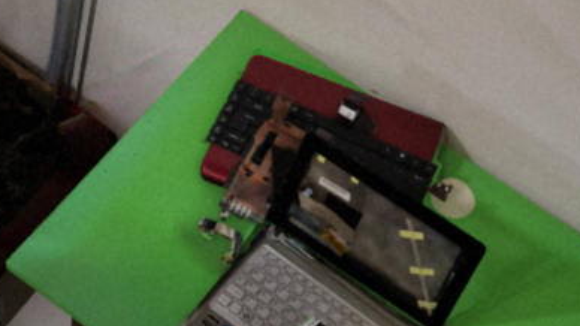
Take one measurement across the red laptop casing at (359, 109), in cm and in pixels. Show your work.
Physical size ≈ 28.8 cm
Edges: (248, 62), (438, 143)
Size in pixels = √((438 - 248)² + (143 - 62)²) = 207 px
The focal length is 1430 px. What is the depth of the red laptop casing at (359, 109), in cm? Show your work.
Depth = focal length × physical size / size in pixels = 1430 × 28.8 / 207 = 199.0 cm
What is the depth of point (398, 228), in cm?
178.4
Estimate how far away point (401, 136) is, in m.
1.96
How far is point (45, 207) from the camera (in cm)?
268.5
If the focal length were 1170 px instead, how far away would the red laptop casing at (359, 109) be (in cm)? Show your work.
Depth = focal length × physical size / size in pixels = 1170 × 28.8 / 207 = 162.8 cm
